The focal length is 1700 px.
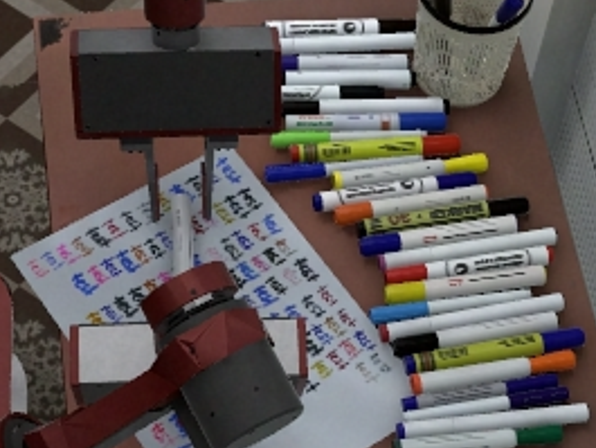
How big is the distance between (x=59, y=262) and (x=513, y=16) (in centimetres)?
42.3

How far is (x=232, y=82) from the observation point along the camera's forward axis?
131.8 cm

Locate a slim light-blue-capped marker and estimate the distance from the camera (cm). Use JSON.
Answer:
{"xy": [423, 311], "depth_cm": 137.5}

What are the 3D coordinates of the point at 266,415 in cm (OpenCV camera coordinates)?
(-1.8, 11.0, 97.6)

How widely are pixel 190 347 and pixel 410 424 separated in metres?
0.370

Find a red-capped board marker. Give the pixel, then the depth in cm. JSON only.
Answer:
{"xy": [518, 260], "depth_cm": 140.0}

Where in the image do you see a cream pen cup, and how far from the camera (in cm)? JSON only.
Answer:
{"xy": [504, 37], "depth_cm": 141.7}

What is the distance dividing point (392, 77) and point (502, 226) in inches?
6.91

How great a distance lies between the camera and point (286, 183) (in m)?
1.447

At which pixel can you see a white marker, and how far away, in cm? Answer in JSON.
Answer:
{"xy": [468, 422], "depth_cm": 131.9}

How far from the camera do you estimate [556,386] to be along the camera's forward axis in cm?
134.7

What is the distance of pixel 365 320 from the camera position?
4.517 feet

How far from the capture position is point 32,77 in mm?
2450

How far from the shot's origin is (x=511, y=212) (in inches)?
56.18

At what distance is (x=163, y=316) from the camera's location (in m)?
1.000

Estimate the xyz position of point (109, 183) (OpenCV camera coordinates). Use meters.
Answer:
(-0.158, -0.034, 1.437)

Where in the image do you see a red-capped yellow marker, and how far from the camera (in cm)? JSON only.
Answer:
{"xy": [313, 154], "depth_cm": 144.7}

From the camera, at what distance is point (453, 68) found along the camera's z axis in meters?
1.450

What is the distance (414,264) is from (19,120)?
1132mm
